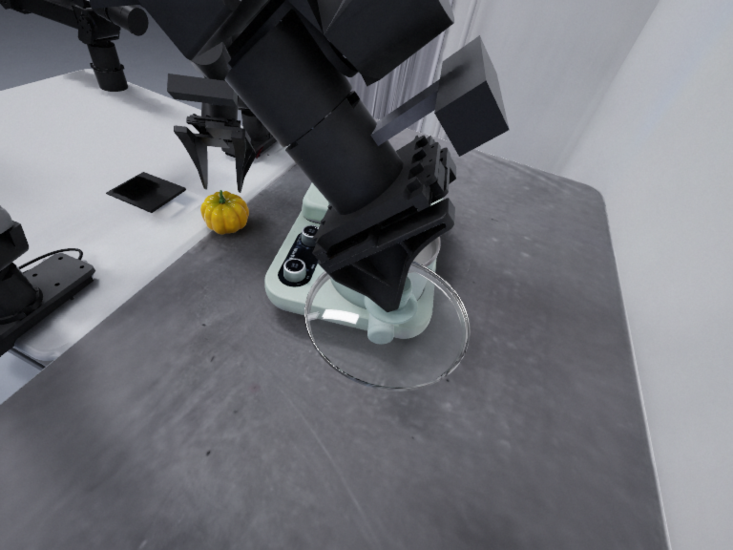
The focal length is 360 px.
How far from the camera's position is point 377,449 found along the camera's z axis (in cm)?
44.4

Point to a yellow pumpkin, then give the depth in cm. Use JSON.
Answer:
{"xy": [216, 210], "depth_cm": 63.4}

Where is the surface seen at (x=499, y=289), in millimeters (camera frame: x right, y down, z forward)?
(250, 28, 674)

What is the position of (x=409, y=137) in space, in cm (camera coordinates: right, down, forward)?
(13.1, -41.2, 107.9)

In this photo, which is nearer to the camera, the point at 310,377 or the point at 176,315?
the point at 310,377

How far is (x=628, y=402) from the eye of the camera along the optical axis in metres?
0.54

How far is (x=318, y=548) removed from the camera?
1.208 feet

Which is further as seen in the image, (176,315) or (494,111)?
(176,315)

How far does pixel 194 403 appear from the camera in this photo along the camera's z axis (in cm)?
45.1

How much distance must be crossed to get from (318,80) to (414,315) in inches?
7.98

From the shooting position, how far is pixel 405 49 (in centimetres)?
17.8

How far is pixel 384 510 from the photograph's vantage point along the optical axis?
1.312 ft

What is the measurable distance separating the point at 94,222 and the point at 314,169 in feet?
2.02

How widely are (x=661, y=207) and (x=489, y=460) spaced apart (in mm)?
606

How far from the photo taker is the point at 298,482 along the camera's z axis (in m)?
0.41

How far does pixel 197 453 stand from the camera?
41.3 cm

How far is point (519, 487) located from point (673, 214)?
1.857 feet

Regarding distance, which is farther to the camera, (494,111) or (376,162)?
(376,162)
